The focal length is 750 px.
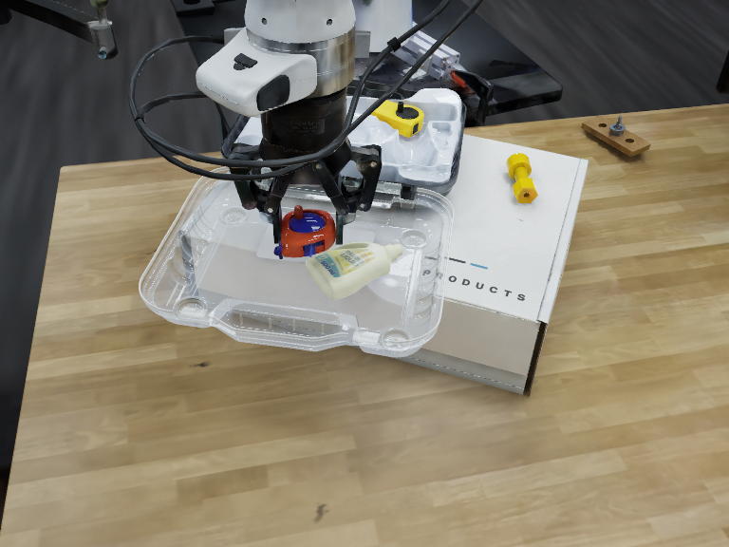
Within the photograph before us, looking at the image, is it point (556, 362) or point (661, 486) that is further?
point (556, 362)

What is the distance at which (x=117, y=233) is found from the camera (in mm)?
1020

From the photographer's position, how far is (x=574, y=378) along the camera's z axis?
844mm

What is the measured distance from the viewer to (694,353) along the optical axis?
87.7cm

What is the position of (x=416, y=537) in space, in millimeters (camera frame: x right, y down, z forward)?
(48, 244, 695)

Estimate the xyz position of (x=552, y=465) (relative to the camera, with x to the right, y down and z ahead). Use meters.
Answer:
(0.190, 0.194, 0.756)

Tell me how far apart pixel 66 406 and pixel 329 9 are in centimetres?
50.6

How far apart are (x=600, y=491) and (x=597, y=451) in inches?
1.87

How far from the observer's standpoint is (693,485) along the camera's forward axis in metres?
0.743

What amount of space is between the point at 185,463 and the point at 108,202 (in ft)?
1.553

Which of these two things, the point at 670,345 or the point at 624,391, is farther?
the point at 670,345

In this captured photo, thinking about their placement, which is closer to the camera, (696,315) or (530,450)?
(530,450)

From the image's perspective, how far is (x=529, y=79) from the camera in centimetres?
137.4

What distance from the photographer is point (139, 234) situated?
3.344ft

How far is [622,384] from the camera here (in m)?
0.839

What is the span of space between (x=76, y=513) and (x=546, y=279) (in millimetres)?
522

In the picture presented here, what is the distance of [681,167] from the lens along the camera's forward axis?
1174 millimetres

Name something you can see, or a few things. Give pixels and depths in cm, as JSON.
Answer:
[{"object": "bottle", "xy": [334, 279], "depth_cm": 74.4}, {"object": "wooden block", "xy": [624, 141], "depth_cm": 118.6}]
